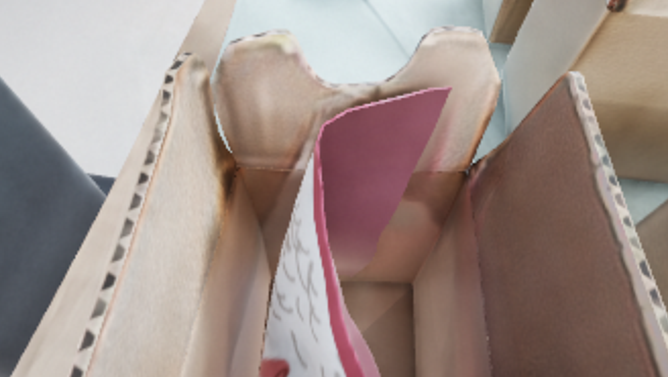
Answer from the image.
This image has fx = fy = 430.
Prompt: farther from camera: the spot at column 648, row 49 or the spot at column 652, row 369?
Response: spot at column 648, row 49

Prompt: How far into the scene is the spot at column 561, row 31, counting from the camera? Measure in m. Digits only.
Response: 0.286

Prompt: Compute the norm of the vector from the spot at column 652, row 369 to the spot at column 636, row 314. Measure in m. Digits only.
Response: 0.012

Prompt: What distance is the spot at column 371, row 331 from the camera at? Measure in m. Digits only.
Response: 0.274

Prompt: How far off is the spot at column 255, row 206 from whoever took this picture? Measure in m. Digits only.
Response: 0.208

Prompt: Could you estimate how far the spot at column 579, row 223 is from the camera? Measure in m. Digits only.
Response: 0.118

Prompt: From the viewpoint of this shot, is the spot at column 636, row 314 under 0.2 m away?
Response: Yes.

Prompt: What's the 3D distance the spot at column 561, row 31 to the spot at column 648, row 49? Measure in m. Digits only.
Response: 0.055

